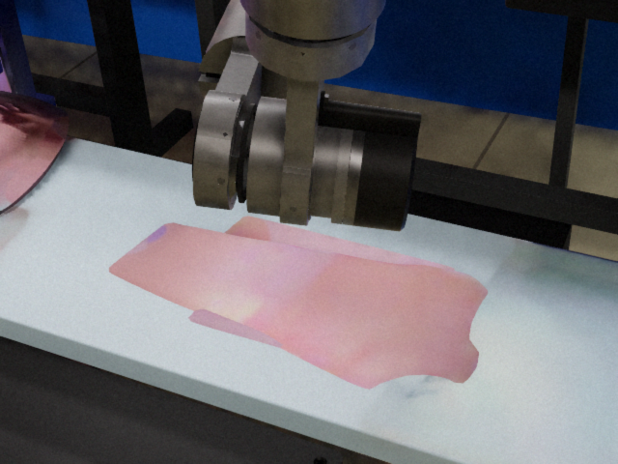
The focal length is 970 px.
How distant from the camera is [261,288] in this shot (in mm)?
982

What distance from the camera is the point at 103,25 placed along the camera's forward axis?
1.731 metres

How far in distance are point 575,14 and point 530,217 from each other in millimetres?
389

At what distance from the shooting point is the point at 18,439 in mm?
948

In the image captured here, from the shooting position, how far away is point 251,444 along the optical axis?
3.048ft

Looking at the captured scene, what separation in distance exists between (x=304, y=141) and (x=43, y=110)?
87.5cm

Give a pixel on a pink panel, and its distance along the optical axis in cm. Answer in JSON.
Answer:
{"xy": [314, 291], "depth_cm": 97.3}

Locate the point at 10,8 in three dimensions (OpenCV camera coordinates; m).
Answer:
(-0.449, -0.336, 1.465)

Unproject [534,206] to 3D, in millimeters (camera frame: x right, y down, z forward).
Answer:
(357, -41, 1543)

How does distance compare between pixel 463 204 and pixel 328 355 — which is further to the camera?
pixel 463 204

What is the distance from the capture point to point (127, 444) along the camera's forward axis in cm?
93.6

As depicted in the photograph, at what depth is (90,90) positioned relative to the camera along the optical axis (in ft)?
6.208

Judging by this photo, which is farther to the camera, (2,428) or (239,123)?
(2,428)

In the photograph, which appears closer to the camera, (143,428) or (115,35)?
(143,428)

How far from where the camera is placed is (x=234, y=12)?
61.8cm

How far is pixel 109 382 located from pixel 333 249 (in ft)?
0.886

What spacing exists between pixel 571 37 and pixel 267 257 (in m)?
0.861

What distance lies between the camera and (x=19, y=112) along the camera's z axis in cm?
125.0
